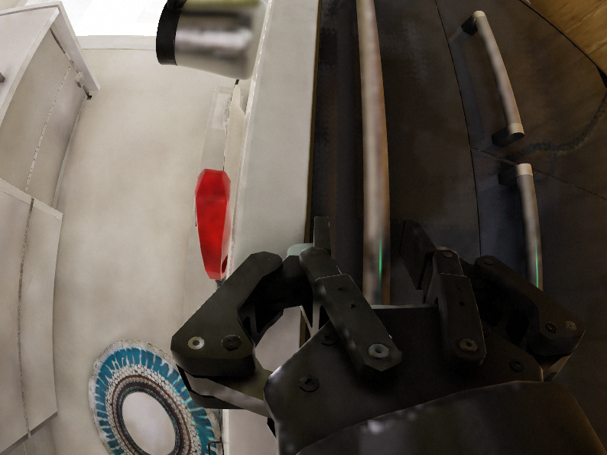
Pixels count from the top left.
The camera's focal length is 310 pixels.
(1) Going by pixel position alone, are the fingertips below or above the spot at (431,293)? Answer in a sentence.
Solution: In the picture, the fingertips are above the spot at (431,293).
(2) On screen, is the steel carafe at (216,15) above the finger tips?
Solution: Yes.
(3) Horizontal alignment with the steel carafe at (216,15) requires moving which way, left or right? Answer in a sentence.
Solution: For the steel carafe at (216,15), it's left.
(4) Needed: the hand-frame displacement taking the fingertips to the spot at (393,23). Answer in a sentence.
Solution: Head 2.1 inches to the right, 5.8 inches up and 6.6 inches forward.
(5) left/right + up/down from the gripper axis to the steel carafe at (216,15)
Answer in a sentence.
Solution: To line the gripper up with the steel carafe at (216,15) in its own frame, it should move 7.1 inches to the left and 8.1 inches up.
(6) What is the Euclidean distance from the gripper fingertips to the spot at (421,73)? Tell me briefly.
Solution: Around 7.1 inches, I'd say.
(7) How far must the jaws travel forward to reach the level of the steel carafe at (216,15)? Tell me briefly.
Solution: Close to 13.7 inches.
